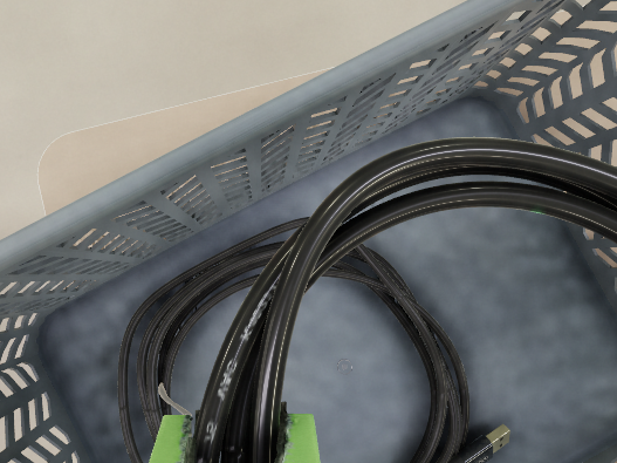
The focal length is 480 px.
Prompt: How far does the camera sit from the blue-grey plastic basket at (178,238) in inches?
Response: 9.4 inches

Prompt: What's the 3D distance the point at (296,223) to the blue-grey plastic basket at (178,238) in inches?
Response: 2.4 inches

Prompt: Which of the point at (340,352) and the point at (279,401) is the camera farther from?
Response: The point at (340,352)

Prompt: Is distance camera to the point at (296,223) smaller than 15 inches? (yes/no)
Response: Yes

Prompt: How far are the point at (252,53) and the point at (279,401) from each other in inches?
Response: 47.0 inches

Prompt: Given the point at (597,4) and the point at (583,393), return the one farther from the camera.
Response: The point at (583,393)

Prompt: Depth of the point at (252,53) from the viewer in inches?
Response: 46.6 inches

